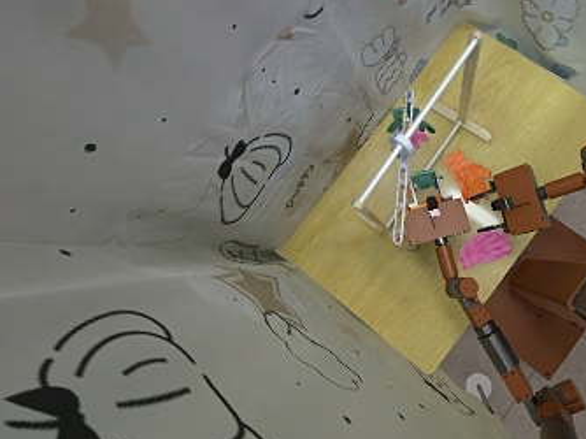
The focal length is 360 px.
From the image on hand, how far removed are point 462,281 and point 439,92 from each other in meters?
0.420

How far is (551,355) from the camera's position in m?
1.259

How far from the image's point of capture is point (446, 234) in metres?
0.834

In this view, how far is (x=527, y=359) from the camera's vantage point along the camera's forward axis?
1296mm

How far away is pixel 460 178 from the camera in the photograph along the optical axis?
102.1 cm

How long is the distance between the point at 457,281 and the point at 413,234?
15.7 cm

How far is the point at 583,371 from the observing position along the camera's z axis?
1413 millimetres

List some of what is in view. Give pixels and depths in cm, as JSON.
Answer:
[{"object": "clothes rack", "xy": [469, 67], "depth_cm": 74.0}, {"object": "white plastic hanger", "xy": [407, 123], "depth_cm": 80.9}, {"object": "orange glove", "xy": [458, 164], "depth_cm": 103.6}, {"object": "pink glove", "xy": [493, 246], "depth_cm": 97.1}]

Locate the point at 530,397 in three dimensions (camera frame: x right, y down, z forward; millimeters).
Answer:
(553, 393, 706)

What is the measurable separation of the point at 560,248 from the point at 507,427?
88.5 cm

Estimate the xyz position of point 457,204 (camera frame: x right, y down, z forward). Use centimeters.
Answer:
(45.5, -3.8, 83.5)

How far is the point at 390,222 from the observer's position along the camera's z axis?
1.086 m

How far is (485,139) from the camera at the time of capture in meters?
1.002

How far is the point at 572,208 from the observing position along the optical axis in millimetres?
1468
